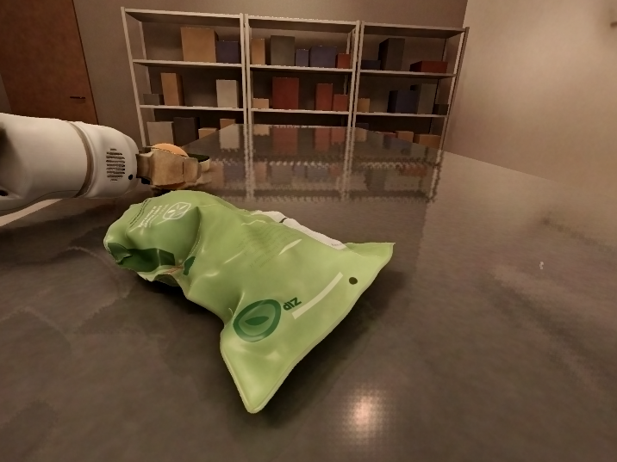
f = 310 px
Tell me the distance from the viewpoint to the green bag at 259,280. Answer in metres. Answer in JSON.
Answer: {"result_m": 0.163}
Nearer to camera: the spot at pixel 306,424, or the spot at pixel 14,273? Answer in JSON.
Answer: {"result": "spot at pixel 306,424"}
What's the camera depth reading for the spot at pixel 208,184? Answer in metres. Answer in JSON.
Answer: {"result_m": 0.529}
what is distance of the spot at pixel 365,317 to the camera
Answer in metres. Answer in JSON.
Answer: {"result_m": 0.209}
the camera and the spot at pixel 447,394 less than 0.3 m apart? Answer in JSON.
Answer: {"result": true}
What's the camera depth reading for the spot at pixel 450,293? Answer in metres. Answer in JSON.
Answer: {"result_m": 0.240}
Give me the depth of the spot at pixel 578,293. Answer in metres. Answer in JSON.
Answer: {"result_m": 0.249}
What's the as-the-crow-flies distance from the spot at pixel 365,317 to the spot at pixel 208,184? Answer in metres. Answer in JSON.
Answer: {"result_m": 0.407}
